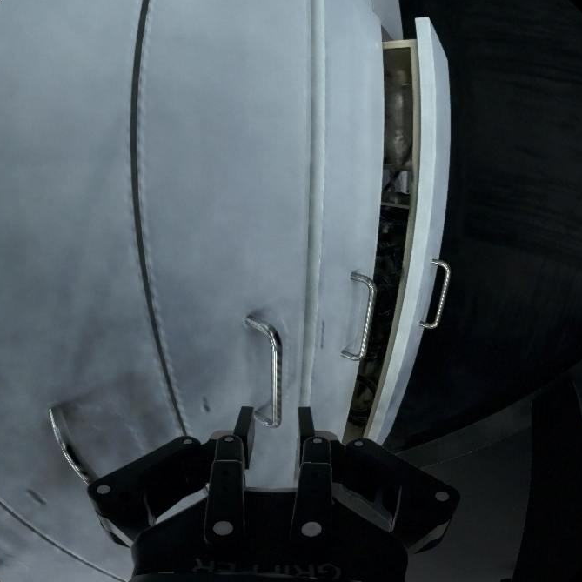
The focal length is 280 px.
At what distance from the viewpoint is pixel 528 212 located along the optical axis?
1.239ft

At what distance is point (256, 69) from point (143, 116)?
0.086m

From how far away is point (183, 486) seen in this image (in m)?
0.102

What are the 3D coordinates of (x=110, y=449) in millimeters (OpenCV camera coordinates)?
(-109, 97, 126)

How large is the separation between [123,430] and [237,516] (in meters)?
0.111

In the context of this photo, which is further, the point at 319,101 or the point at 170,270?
the point at 319,101

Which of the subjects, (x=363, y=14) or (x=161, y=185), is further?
(x=363, y=14)

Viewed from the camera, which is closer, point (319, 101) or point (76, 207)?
point (76, 207)

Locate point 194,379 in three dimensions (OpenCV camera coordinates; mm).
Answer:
(-65, 60, 174)

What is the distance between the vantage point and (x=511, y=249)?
0.419 m

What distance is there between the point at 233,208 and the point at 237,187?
0.53 inches

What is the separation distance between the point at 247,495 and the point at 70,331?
0.104 metres

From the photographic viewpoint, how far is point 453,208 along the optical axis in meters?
0.475

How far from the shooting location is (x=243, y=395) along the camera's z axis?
22.1 centimetres

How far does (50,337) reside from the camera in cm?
9.3

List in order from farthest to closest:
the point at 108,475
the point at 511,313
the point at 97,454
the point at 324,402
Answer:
the point at 511,313, the point at 324,402, the point at 97,454, the point at 108,475

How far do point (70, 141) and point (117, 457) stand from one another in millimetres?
176

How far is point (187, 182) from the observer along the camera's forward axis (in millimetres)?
135

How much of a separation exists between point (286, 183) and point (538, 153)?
0.505 metres

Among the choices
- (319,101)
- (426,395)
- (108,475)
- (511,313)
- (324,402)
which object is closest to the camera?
(108,475)

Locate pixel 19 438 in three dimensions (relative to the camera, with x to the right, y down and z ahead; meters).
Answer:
(-0.135, 0.075, 0.079)

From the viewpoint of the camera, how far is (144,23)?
7.9 centimetres

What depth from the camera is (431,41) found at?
0.207 meters
